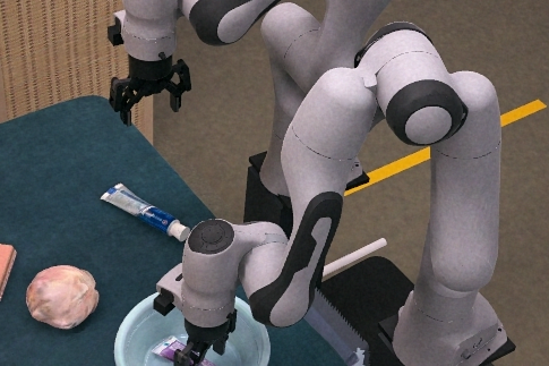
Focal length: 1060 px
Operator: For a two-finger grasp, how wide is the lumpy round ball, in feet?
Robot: 0.4
